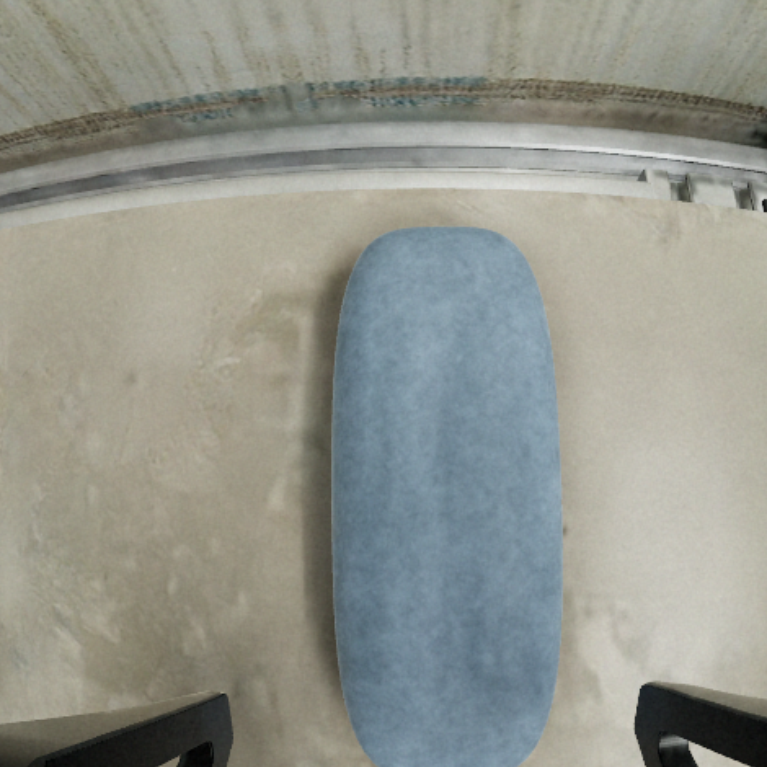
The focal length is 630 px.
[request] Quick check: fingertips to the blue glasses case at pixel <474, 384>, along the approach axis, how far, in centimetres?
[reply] 4.4 cm.
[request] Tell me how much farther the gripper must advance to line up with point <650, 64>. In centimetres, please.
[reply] 10.9 cm.
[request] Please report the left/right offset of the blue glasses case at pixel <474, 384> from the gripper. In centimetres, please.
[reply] Right: 1.1 cm.
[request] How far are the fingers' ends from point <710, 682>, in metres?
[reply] 0.117 m.
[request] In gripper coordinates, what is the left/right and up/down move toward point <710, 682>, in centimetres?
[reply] Right: 9.7 cm, then down: 2.9 cm.
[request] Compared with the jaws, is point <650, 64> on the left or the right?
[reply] Right.
